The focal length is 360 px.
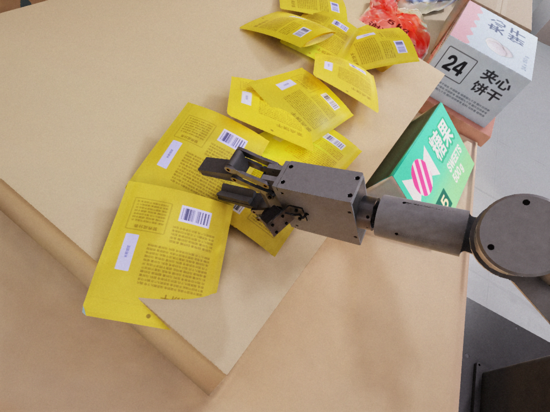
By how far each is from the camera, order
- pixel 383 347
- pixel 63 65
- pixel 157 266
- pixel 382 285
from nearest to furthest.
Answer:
pixel 157 266 < pixel 63 65 < pixel 383 347 < pixel 382 285

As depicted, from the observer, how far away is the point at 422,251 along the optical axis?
862 mm

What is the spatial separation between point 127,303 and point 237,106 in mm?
337

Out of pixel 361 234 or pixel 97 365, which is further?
pixel 97 365

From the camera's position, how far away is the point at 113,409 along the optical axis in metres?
0.532

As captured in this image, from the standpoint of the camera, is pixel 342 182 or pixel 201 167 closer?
pixel 342 182

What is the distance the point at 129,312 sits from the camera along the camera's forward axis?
447mm

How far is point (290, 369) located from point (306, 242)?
0.780 feet

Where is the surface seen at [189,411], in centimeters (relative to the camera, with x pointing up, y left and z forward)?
(-31.7, 13.2, 55.6)

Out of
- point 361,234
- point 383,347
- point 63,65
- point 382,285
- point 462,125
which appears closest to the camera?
point 361,234

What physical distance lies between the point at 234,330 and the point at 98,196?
270mm

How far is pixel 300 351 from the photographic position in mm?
652

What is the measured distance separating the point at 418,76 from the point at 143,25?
2.243 ft

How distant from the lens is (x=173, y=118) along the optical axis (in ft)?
2.092

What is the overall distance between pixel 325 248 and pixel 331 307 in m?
0.132

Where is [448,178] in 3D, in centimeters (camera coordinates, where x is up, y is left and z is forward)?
(7.5, -47.3, 98.4)

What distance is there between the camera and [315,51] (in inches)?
34.10

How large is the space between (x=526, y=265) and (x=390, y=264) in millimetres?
576

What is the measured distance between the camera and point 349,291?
74.8 centimetres

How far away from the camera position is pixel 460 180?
102.4 cm

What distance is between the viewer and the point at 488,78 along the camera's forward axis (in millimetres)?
1075

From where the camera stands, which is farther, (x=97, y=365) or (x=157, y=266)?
(x=97, y=365)

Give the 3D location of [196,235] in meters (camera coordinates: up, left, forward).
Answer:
(-0.040, 0.107, 0.491)
